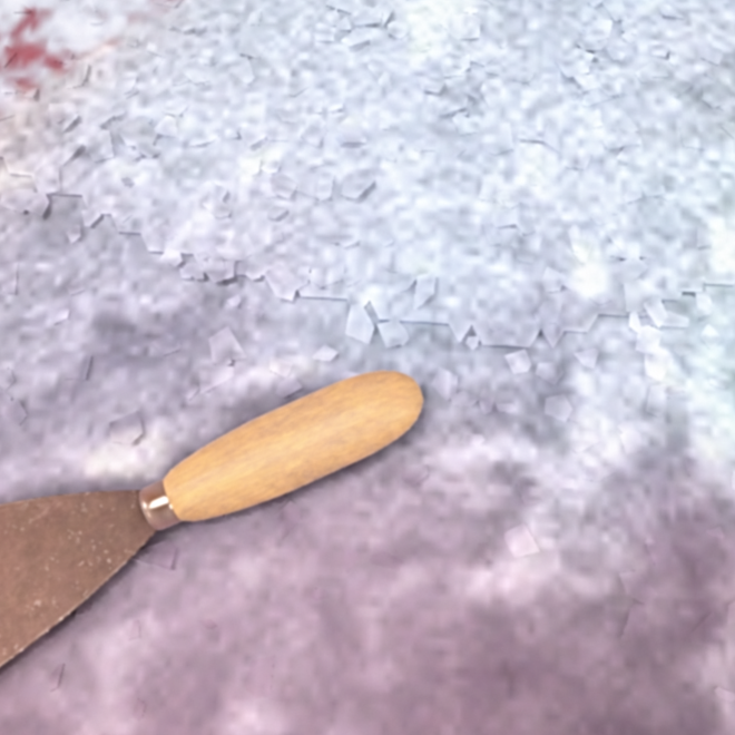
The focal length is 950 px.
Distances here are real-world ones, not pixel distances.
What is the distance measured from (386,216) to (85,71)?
147mm

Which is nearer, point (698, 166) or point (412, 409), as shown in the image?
point (412, 409)

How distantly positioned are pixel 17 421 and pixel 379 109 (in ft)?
0.62

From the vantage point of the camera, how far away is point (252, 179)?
1.270 ft

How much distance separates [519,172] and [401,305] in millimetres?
76

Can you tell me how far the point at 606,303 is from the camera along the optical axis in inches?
14.45

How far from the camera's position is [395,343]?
366 mm

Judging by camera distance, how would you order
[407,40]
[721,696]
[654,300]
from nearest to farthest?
[721,696], [654,300], [407,40]

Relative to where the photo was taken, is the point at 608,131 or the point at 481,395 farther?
the point at 608,131

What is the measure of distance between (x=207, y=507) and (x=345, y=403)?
0.06 meters

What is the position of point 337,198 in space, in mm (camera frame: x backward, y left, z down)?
(-384, 12, -69)

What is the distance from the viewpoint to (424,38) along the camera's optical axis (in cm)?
40.3

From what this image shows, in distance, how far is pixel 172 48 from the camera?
1.337 feet

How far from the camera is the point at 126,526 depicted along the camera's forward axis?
13.37 inches

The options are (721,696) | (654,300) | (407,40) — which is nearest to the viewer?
(721,696)

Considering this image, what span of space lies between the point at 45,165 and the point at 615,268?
9.30 inches

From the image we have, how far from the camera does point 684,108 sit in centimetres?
38.9

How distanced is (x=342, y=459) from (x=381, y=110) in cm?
15.2

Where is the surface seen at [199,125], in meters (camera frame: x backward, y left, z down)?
(-0.395, 0.070, -0.102)

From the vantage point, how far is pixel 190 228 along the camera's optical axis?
15.12 inches

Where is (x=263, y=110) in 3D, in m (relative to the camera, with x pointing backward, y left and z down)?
(-0.395, 0.044, -0.108)

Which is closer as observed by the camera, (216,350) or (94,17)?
(216,350)

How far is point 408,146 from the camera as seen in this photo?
1.273 feet
